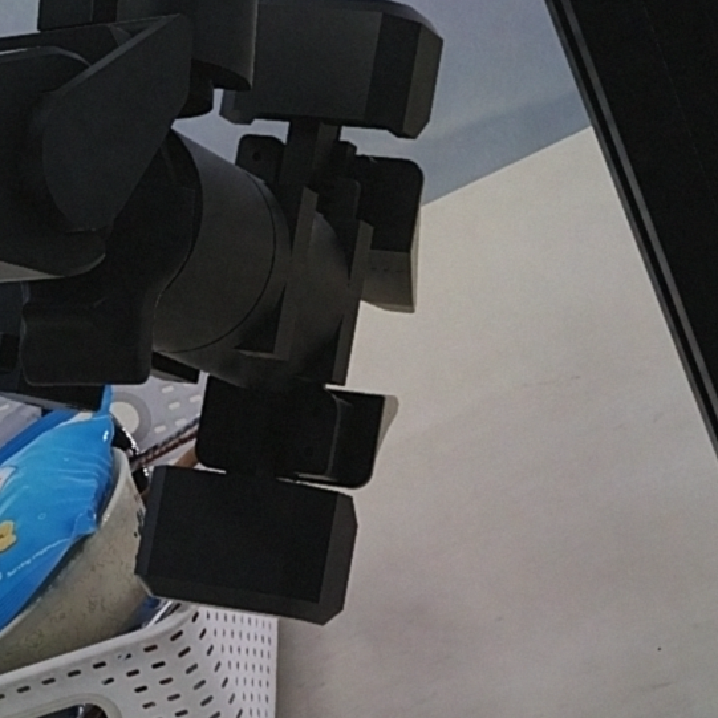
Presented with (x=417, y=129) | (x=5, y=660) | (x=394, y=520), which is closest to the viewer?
(x=417, y=129)

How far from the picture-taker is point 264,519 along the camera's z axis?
87.0 centimetres

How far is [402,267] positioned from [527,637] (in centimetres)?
22.5

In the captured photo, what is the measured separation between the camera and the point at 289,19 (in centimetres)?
89.8

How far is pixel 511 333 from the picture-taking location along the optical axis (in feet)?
4.222

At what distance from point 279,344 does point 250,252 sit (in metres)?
0.034

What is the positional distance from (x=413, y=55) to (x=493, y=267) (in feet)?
1.504

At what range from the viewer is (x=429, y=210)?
4.636 feet

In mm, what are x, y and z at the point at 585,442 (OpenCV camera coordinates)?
(91, 33, 1192)

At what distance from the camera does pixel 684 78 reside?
468 millimetres

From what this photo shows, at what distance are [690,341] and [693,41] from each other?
0.053 metres

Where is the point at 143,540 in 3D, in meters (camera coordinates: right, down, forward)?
(-0.064, 0.054, 0.891)

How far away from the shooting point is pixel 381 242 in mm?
907

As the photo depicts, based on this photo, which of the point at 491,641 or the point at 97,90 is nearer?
the point at 97,90

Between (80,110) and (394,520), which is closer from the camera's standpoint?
(80,110)

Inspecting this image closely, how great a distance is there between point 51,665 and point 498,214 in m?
0.433

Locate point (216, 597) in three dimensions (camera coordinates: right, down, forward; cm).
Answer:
(-4.2, 7.0, 87.5)

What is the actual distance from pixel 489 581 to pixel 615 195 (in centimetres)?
28.1

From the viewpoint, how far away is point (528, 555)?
1140 millimetres

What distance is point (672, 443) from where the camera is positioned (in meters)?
1.168

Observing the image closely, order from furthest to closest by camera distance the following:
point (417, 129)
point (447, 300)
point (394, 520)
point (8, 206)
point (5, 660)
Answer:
point (447, 300)
point (394, 520)
point (5, 660)
point (417, 129)
point (8, 206)

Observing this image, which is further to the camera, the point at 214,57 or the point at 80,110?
the point at 214,57

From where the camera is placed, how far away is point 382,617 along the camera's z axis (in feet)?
3.745
